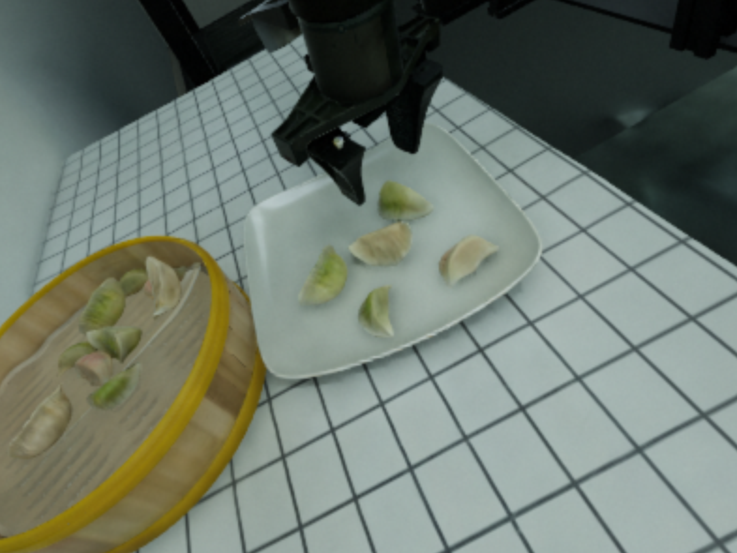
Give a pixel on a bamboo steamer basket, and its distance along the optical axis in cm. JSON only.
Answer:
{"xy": [210, 385], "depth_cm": 28.8}

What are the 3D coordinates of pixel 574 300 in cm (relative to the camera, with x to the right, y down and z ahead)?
(14.2, 1.7, 30.5)

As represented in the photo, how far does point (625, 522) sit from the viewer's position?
0.23m

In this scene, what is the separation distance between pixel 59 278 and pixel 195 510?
26.4 centimetres

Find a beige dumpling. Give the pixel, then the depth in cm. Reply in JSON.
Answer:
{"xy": [27, 441], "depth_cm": 32.6}

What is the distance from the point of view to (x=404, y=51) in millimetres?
289

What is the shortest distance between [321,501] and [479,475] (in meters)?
0.10

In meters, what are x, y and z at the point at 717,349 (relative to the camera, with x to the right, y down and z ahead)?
(0.202, 0.042, 0.259)

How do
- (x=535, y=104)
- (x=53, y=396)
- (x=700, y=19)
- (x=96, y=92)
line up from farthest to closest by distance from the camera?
(x=535, y=104) → (x=96, y=92) → (x=700, y=19) → (x=53, y=396)

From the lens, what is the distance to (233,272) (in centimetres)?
43.7

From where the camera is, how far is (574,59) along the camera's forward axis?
1.72 metres

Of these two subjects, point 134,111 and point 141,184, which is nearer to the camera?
point 141,184

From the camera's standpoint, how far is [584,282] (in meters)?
0.31

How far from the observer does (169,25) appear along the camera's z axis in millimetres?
1270

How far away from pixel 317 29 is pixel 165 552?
1.127 ft

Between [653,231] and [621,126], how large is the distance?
1347 mm

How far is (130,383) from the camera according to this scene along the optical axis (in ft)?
1.14

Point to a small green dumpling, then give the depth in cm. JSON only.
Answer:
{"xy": [376, 315], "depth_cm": 31.9}

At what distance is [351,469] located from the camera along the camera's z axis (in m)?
0.28

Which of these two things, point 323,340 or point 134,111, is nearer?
point 323,340
